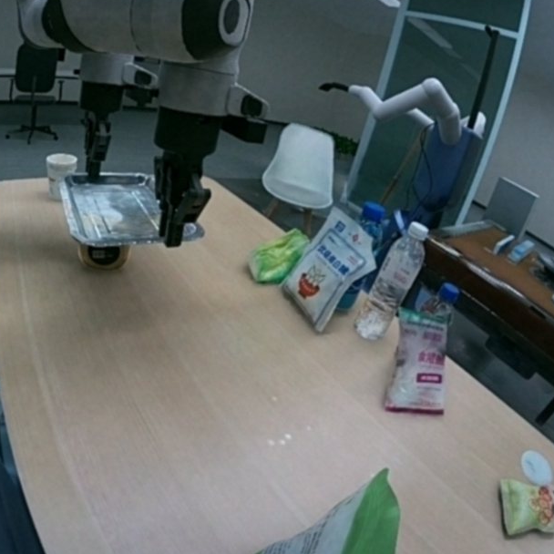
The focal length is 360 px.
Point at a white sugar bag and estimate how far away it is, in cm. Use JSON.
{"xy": [325, 275], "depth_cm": 58.8}
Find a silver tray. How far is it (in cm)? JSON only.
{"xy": [90, 205], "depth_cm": 52.5}
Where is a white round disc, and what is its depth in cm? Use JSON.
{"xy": [532, 471], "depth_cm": 33.7}
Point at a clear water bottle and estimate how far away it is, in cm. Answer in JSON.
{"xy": [408, 256], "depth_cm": 51.7}
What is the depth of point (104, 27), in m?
0.251
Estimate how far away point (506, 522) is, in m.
0.260
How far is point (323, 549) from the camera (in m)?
0.164
